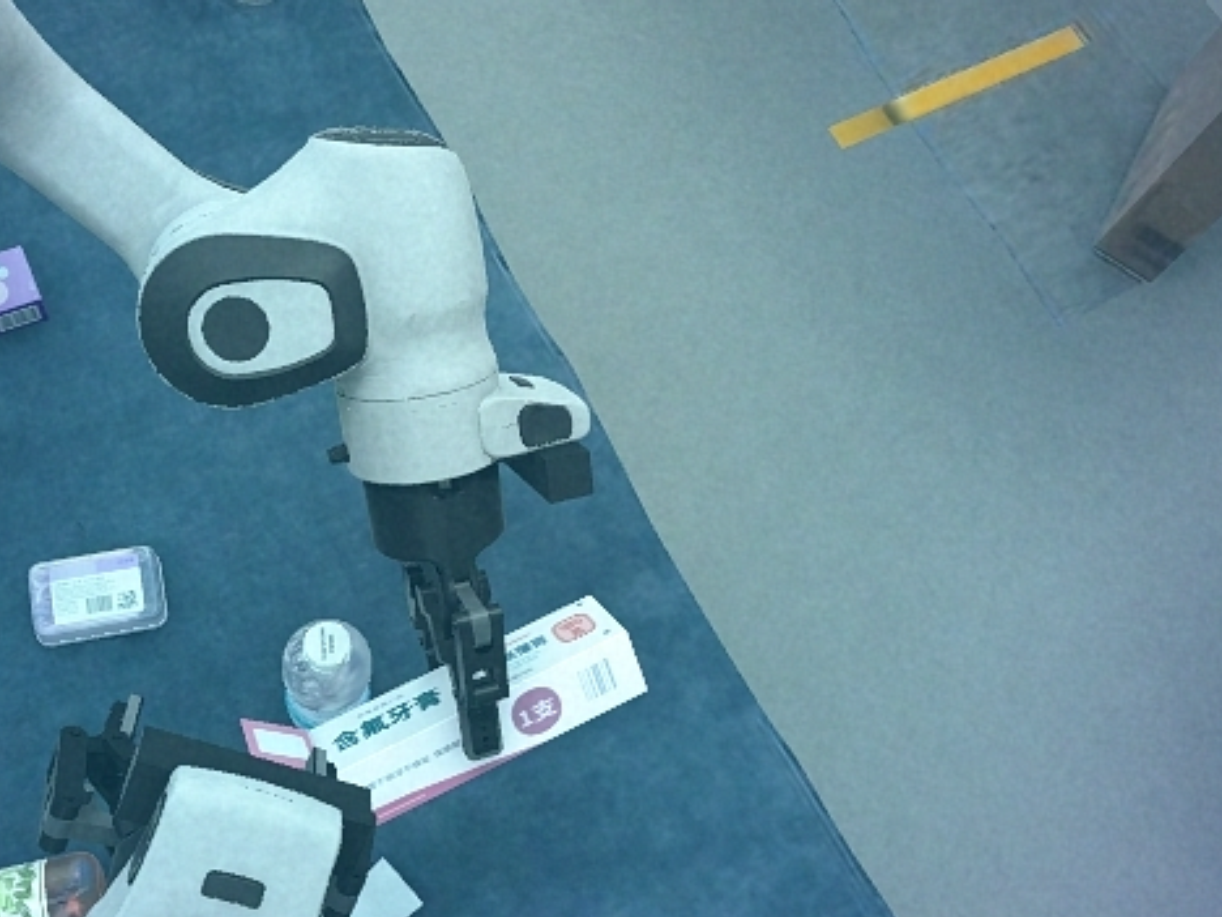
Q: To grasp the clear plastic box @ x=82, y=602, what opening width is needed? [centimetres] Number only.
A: 6.2
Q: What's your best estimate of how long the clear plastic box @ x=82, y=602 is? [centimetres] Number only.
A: 9.5
